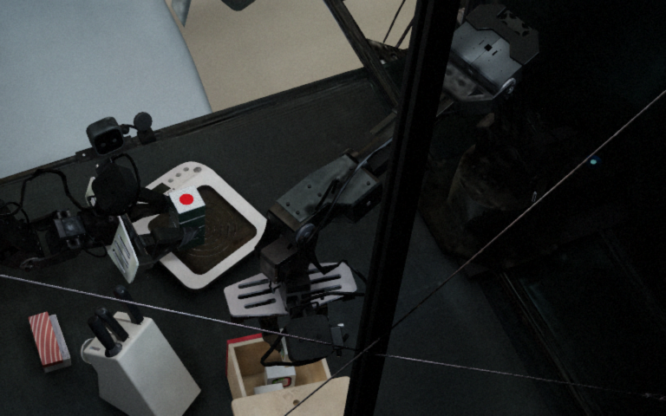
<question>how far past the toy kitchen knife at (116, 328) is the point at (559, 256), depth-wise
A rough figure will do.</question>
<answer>Something like 1 foot.</answer>
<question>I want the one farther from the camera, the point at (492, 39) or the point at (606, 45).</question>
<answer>Looks like the point at (606, 45).</answer>
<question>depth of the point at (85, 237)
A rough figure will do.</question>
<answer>Its depth is about 6 feet.</answer>
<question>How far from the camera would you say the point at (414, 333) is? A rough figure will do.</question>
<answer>I'd say 7 feet.</answer>
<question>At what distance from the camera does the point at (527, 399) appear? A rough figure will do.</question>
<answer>6 feet from the camera.</answer>
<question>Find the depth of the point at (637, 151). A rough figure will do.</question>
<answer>I'd say 7 feet.</answer>
